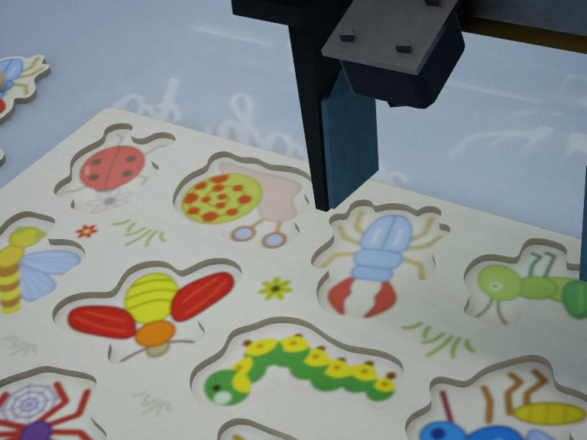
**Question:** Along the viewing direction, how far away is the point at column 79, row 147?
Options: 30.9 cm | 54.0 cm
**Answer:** 54.0 cm

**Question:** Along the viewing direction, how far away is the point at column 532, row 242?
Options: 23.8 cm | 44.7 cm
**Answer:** 44.7 cm

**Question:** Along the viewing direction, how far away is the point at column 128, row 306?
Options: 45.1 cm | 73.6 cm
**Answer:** 45.1 cm

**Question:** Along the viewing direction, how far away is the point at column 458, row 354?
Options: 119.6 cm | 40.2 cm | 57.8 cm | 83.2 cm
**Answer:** 40.2 cm

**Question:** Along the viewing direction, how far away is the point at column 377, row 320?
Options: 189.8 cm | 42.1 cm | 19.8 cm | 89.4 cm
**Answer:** 42.1 cm

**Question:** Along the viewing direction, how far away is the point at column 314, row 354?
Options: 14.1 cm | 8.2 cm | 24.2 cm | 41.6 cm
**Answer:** 41.6 cm

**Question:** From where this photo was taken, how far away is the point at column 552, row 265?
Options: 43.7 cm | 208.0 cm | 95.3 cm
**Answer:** 43.7 cm

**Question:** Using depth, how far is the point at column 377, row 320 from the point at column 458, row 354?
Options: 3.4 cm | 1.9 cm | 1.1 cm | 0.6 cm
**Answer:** 3.4 cm

